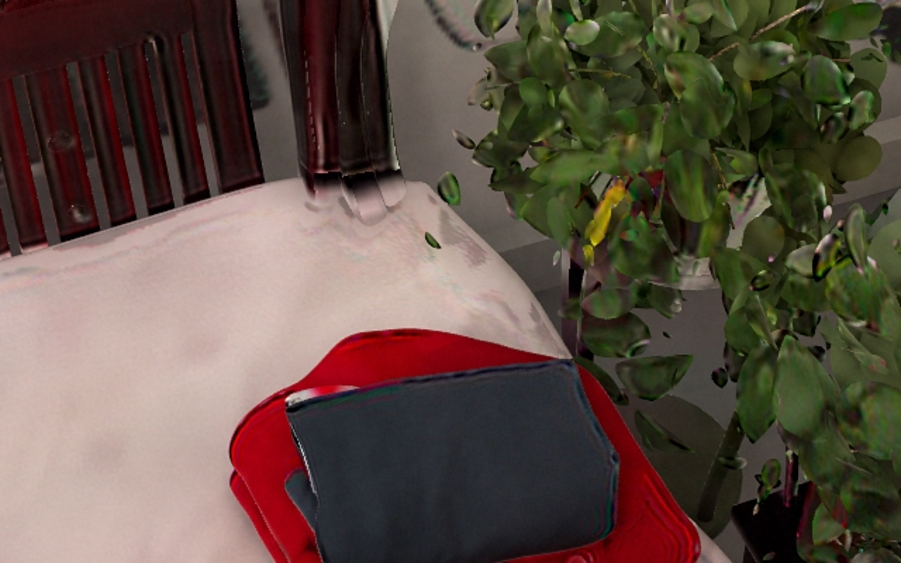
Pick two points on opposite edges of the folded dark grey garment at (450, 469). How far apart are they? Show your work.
Real size ~ 31.7 cm
Edges: (285, 489), (615, 450)
Apparent size = sqrt((615 - 285)**2 + (489 - 450)**2) = 332 px
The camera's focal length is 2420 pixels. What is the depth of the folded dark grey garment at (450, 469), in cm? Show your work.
Depth = focal length * real size / apparent size = 2420 * 31.7 / 332 = 231.1 cm
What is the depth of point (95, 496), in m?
2.46
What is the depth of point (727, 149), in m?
2.35
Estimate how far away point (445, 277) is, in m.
2.62
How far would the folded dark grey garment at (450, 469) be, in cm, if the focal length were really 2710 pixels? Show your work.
Depth = focal length * real size / apparent size = 2710 * 31.7 / 332 = 258.8 cm
